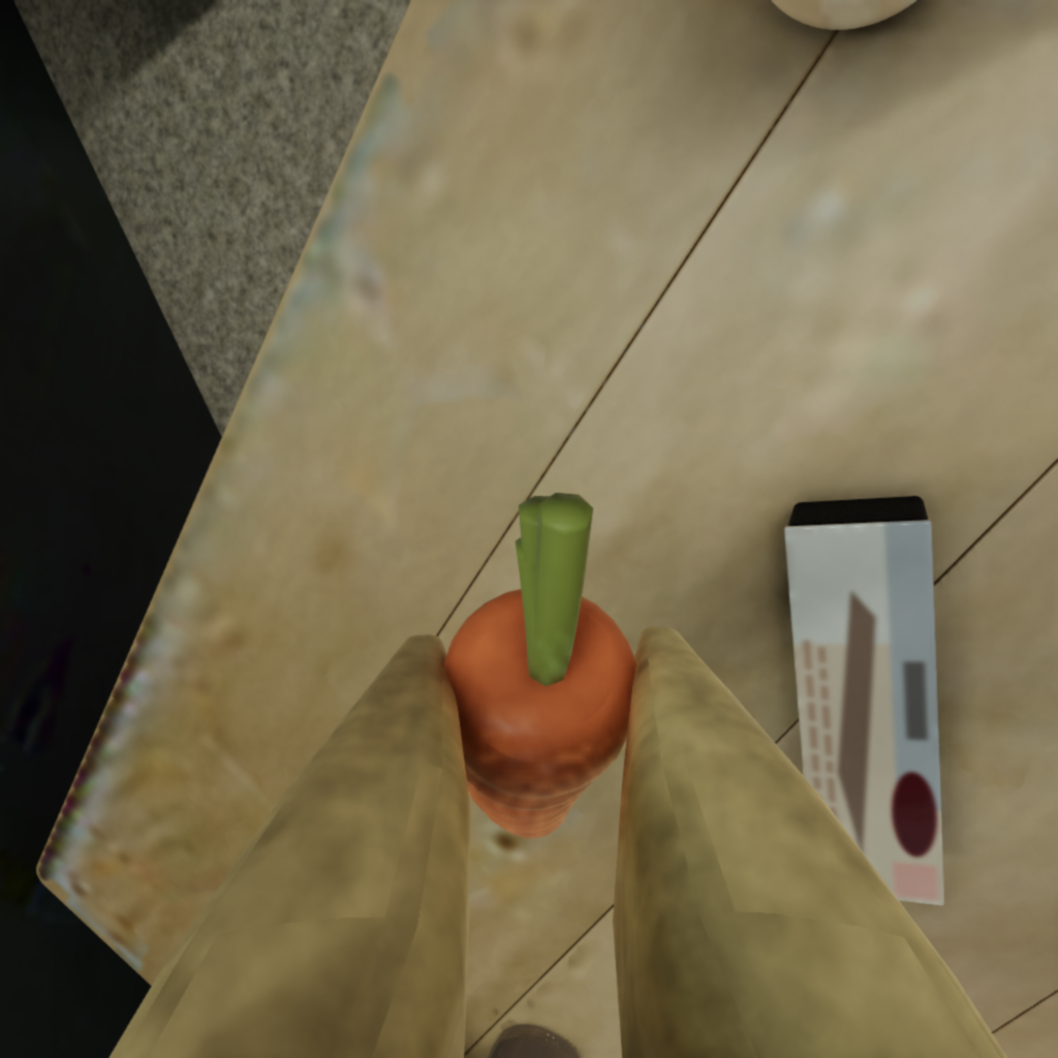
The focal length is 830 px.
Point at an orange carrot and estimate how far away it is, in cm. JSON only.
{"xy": [556, 653], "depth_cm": 11.9}
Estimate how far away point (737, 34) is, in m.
0.292
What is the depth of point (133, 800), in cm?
53.1
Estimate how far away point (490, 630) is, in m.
0.134
